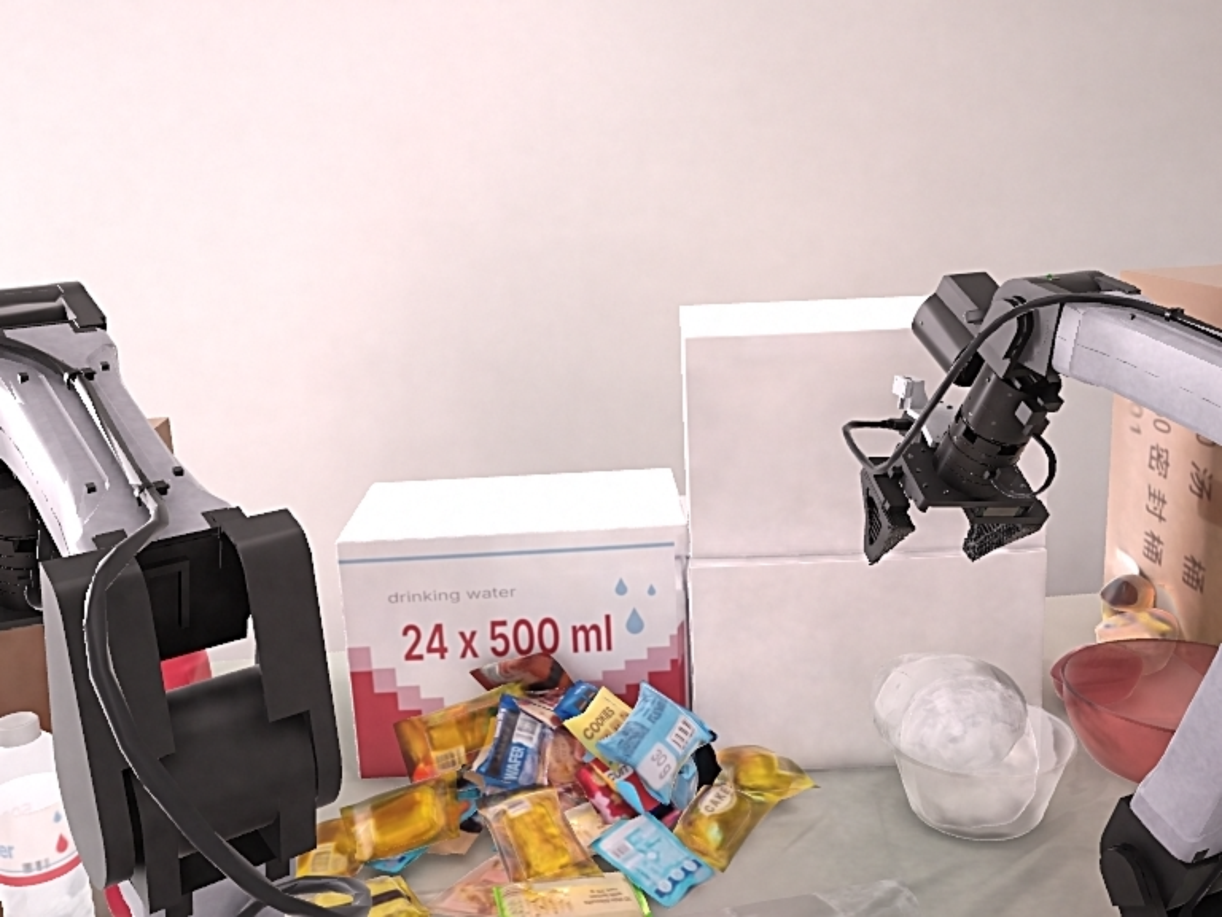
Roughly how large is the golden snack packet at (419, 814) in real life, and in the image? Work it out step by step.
Physical size ≈ 9.6 cm
Opposite edges: (353, 834), (457, 803)
Size in the image = √((457 − 353)² + (834 − 803)²) = 109 px
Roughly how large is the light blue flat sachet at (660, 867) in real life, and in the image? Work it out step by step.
Physical size ≈ 9.3 cm
Opposite edges: (612, 824), (689, 893)
Size in the image = √((689 − 612)² + (893 − 824)²) = 103 px
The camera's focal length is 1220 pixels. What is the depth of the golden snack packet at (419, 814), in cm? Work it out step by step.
Distance from the camera = focal length × physical size ÷ size in the image = 1220 × 9.6 ÷ 109 = 107.4 cm
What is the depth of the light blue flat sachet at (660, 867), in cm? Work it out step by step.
Distance from the camera = focal length × physical size ÷ size in the image = 1220 × 9.3 ÷ 103 = 110.2 cm
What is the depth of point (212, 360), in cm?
246.9
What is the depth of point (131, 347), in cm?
244.8
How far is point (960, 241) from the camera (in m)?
2.55
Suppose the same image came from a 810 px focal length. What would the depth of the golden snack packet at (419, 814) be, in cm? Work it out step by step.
Distance from the camera = focal length × physical size ÷ size in the image = 810 × 9.6 ÷ 109 = 71.3 cm
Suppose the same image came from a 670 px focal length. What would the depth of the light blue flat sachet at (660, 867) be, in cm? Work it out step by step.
Distance from the camera = focal length × physical size ÷ size in the image = 670 × 9.3 ÷ 103 = 60.5 cm
